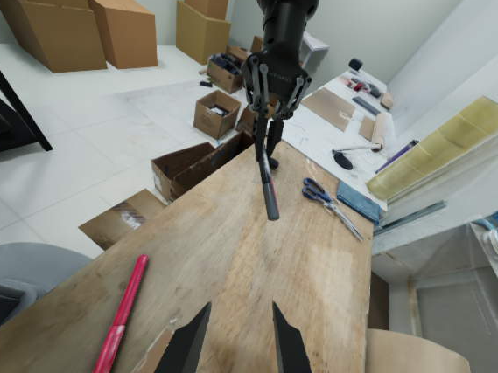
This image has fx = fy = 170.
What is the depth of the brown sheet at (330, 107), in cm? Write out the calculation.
Physical size ≈ 27.7 cm
Edge pixels: (311, 94), (349, 120)
Apparent size = √((349 − 311)² + (120 − 94)²) = 46 px
Distance = focal length × physical size ÷ apparent size = 170 × 27.7 ÷ 46 = 102.4 cm
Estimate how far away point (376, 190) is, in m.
0.616
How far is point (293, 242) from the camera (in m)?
0.395
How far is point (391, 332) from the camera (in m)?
0.314
